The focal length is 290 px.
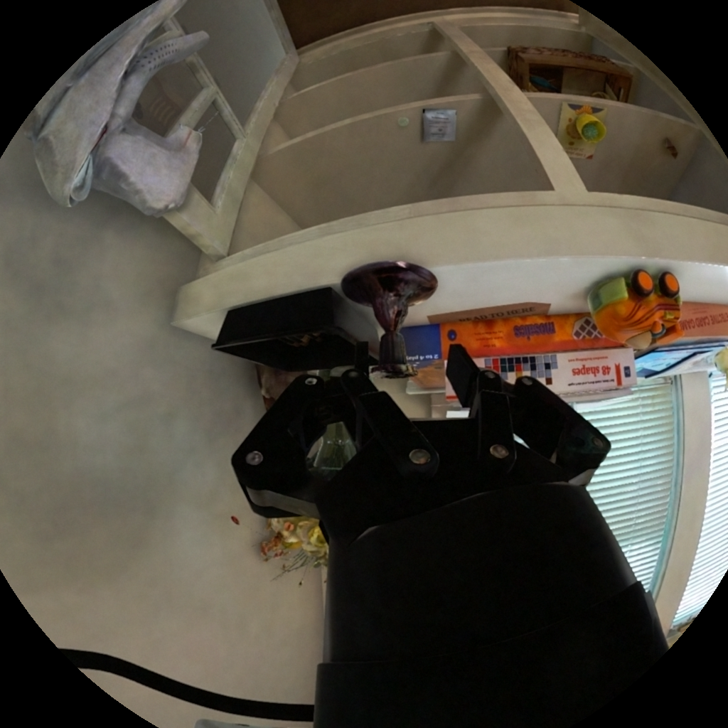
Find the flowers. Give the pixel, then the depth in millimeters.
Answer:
(305, 534), 440 millimeters

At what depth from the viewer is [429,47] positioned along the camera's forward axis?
1.625 ft

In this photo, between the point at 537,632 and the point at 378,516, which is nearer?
the point at 537,632

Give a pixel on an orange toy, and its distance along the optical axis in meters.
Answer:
(621, 302), 0.196 meters

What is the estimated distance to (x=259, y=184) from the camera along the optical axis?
1.794 ft

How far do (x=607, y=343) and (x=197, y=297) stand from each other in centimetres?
56.0

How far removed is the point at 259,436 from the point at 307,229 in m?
0.316

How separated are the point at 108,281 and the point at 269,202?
44.7 centimetres

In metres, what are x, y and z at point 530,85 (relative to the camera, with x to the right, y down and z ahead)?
(0.411, -0.689, 0.383)

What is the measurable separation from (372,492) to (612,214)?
1.057 ft

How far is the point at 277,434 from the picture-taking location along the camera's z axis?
0.090 m

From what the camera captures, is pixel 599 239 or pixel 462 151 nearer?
pixel 599 239

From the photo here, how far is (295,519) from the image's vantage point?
0.499m

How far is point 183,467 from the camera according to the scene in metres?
0.360

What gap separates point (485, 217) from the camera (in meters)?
0.228

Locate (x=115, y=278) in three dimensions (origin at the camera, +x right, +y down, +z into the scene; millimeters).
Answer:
(-330, -114, 270)

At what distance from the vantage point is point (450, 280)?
0.258m

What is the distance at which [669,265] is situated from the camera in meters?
0.159

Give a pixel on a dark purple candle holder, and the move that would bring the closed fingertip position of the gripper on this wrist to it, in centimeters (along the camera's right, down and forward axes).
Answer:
(392, 291), offset (-0.1, -5.9, 7.7)

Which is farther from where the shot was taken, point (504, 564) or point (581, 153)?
point (581, 153)
